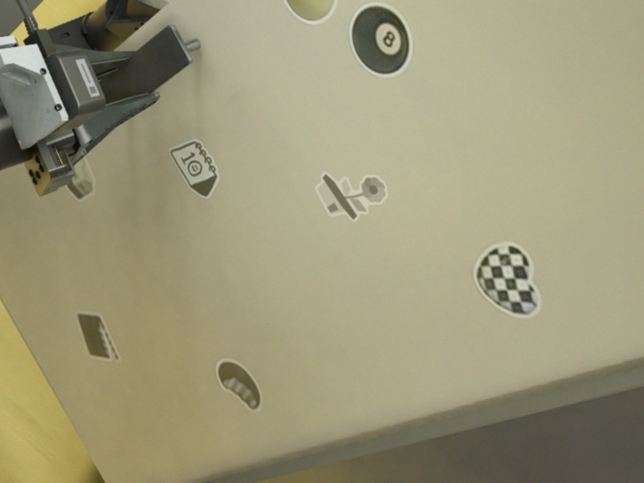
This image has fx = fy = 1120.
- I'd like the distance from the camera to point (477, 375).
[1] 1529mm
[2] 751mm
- 2
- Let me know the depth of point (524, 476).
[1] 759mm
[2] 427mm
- 1
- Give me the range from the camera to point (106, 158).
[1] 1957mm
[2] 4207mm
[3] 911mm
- 3
